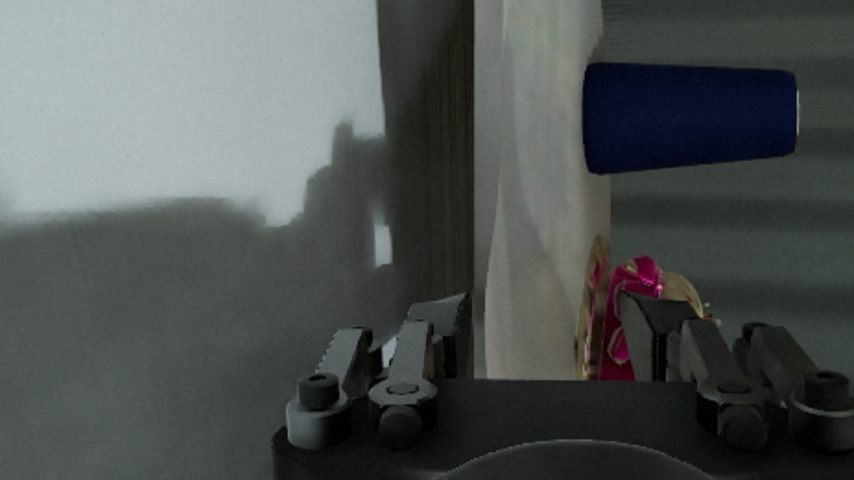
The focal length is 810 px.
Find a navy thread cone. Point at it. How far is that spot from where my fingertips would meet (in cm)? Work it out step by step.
Where the fingertips would meet: pixel (545, 302), depth ≈ 24.0 cm
Navy thread cone: pixel (650, 133), depth ≈ 40.4 cm
Forward = object depth - fingertip depth = 40.4 - 24.0 = 16.4 cm
Right of the fingertips ≈ 6.7 cm
Down from the fingertips ≈ -6.1 cm
Straight-line distance = √(forward² + right² + down²) = √(16.4² + 6.7² + (-6.1)²) = 18.7 cm
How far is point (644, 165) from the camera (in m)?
0.419
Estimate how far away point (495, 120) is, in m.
0.192
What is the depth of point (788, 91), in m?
0.391
